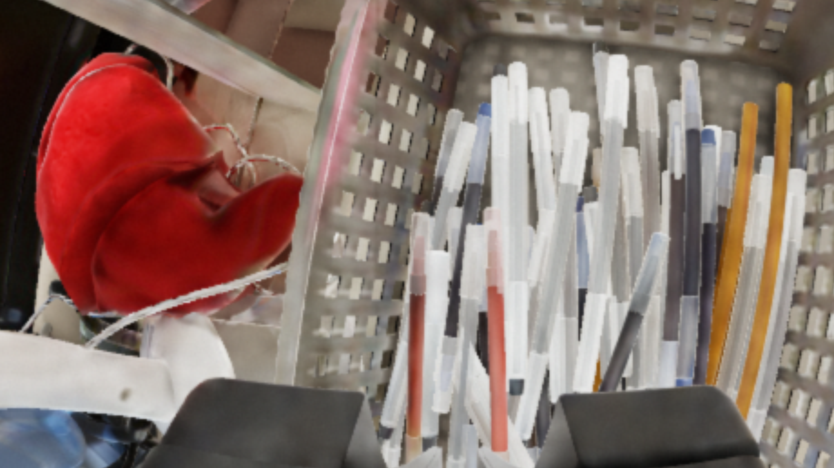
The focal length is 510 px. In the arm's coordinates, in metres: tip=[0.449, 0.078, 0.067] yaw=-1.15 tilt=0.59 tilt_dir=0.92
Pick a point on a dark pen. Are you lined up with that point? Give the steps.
Dark pen: at (693, 247)
Going straight down, the gripper lands at: (495, 417)
Error right in the image ≈ 0.078 m
Error up in the image ≈ 0.068 m
Image right, in the arm's axes = (cos(yaw), sin(yaw)) = (cos(-1.15), sin(-1.15)) = (0.408, -0.913)
Image up, in the arm's axes = (-sin(yaw), cos(yaw)) = (0.913, 0.408)
Move = error right × image right + error up × image up = 0.078 × (0.408, -0.913) + 0.068 × (0.913, 0.408) = (0.094, -0.043) m
New position = tip + move = (0.449, 0.078) + (0.094, -0.043) = (0.543, 0.035) m
Length of the move = √(0.094² + (-0.043)²) = 0.103 m
Lined up (within 0.02 m)? 0.103 ≥ 0.02, so no
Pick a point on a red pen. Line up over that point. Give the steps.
Red pen: at (501, 396)
Going straight down, the gripper lands at: (495, 417)
Error right in the image ≈ 0.001 m
Error up in the image ≈ 0.008 m
Image right, in the arm's axes = (cos(yaw), sin(yaw)) = (cos(-1.15), sin(-1.15)) = (0.408, -0.913)
Image up, in the arm's axes = (-sin(yaw), cos(yaw)) = (0.913, 0.408)
Move = error right × image right + error up × image up = 0.001 × (0.408, -0.913) + 0.008 × (0.913, 0.408) = (0.008, 0.002) m
New position = tip + move = (0.449, 0.078) + (0.008, 0.002) = (0.457, 0.080) m
Length of the move = √(0.008² + 0.002²) = 0.008 m
Lined up to begin with (within 0.02 m)? 0.008 < 0.02, so yes
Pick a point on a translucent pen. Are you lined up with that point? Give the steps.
Translucent pen: at (613, 93)
Going straight down, the gripper lands at: (495, 417)
Error right in the image ≈ 0.047 m
Error up in the image ≈ 0.134 m
Image right, in the arm's axes = (cos(yaw), sin(yaw)) = (cos(-1.15), sin(-1.15)) = (0.408, -0.913)
Image up, in the arm's axes = (-sin(yaw), cos(yaw)) = (0.913, 0.408)
Move = error right × image right + error up × image up = 0.047 × (0.408, -0.913) + 0.134 × (0.913, 0.408) = (0.142, 0.012) m
New position = tip + move = (0.449, 0.078) + (0.142, 0.012) = (0.591, 0.090) m
Length of the move = √(0.142² + 0.012²) = 0.143 m
Lined up (within 0.02 m)? 0.143 ≥ 0.02, so no
